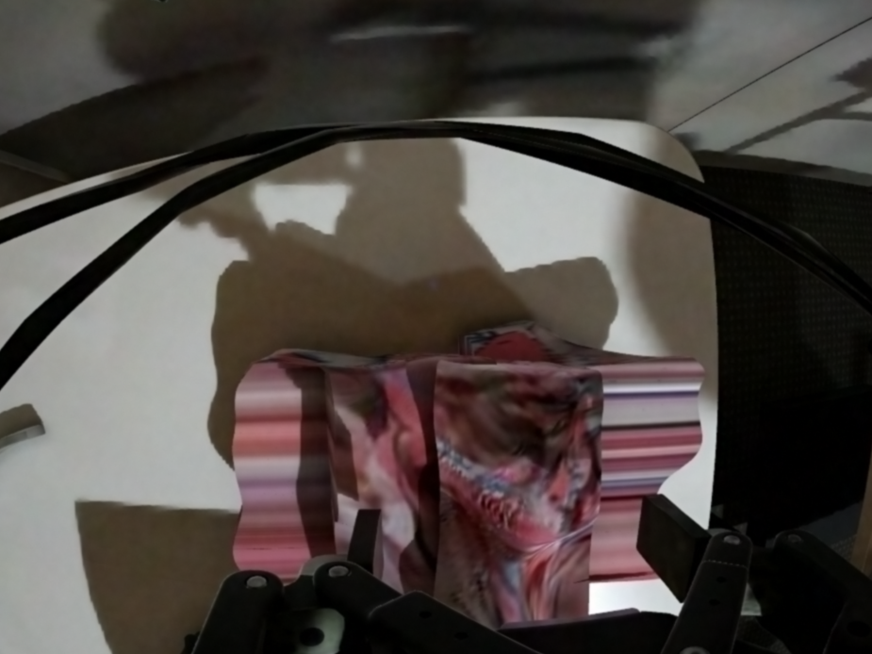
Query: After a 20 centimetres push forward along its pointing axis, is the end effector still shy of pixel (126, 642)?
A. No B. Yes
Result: A.
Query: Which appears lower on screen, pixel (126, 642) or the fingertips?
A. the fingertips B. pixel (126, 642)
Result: B.
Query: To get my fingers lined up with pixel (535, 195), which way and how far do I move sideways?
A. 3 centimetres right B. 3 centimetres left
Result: A.
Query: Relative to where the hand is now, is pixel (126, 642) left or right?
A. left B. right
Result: A.
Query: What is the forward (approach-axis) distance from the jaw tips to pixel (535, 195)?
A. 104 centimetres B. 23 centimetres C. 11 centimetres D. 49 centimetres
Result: C.
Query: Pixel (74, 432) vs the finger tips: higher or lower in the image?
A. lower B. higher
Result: B.
